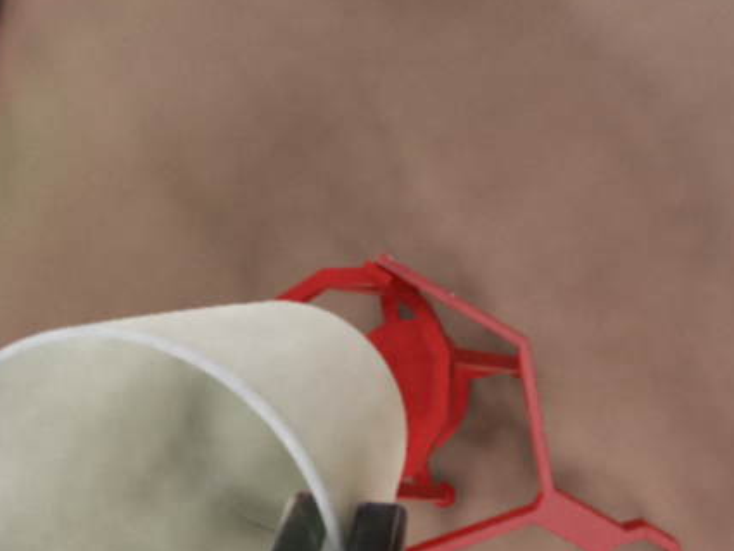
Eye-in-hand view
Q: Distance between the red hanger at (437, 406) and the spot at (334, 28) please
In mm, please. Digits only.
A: 230
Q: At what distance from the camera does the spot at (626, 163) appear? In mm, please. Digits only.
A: 427
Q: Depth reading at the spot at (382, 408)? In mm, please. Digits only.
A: 196
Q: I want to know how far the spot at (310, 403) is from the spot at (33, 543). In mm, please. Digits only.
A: 69
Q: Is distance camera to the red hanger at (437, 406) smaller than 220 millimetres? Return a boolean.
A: False
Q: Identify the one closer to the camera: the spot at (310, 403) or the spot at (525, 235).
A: spot at (310, 403)
